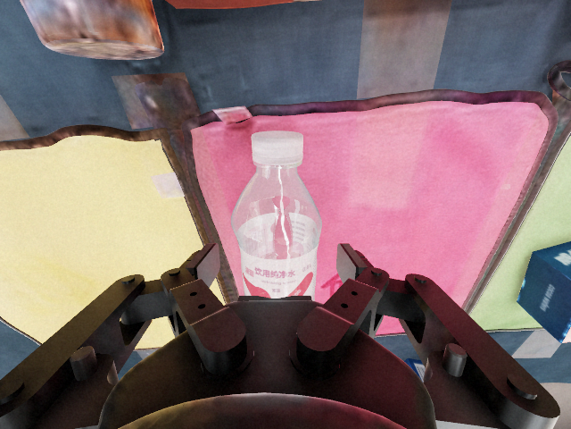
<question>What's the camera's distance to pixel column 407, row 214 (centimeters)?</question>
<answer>19.2</answer>
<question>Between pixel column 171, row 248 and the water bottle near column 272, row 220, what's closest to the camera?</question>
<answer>water bottle near column 272, row 220</answer>
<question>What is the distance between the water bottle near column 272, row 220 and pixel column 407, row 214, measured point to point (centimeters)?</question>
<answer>14.0</answer>
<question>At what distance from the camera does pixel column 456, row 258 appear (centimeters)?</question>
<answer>22.2</answer>
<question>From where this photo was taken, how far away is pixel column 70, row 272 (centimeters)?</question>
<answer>22.5</answer>
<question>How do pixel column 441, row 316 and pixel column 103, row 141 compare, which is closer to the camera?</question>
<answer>pixel column 441, row 316</answer>
